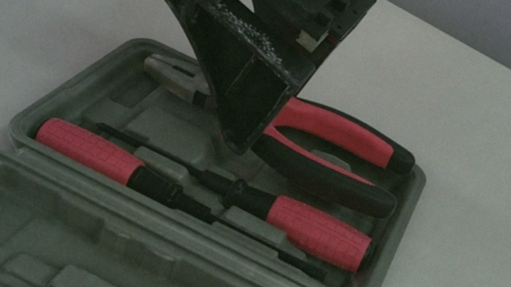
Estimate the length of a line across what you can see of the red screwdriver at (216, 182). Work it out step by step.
True span ≈ 16.3 cm
Endpoints: (96, 123), (369, 259)
Span in the image = √((369 - 96)² + (259 - 123)²) = 305 px
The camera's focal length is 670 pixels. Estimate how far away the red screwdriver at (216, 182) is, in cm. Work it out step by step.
Distance from the camera = focal length × true span / span in the image = 670 × 16.3 / 305 = 35.8 cm
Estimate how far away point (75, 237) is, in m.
0.313
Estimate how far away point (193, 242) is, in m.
0.311
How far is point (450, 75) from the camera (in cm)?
54.2
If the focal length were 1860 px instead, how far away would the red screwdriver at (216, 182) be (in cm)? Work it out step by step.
Distance from the camera = focal length × true span / span in the image = 1860 × 16.3 / 305 = 99.4 cm
